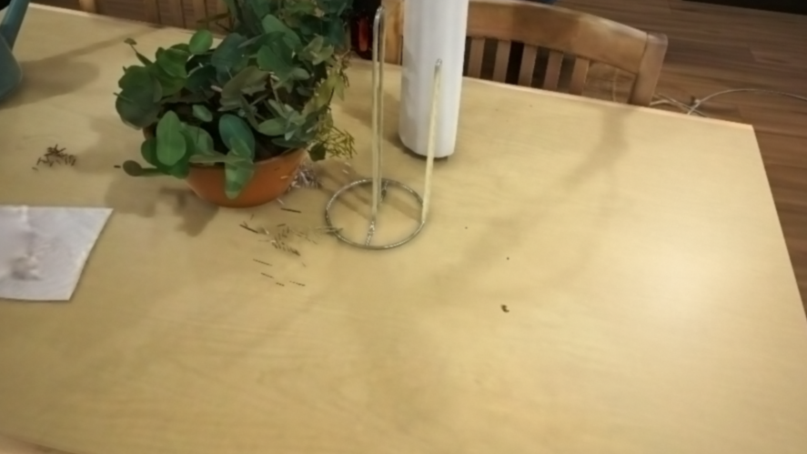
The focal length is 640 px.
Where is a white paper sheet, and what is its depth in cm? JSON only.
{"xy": [46, 267], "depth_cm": 71.9}
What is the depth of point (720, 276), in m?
0.79
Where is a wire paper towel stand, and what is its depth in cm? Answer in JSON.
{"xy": [427, 191], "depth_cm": 77.5}
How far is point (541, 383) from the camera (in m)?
0.66
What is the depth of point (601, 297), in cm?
74.7
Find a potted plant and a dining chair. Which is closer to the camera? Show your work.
Potted plant: pixel (259, 145), depth ≈ 76.6 cm
Dining chair: pixel (544, 17), depth ≈ 105.8 cm
Depths: 76.6 < 105.8
Closer: potted plant
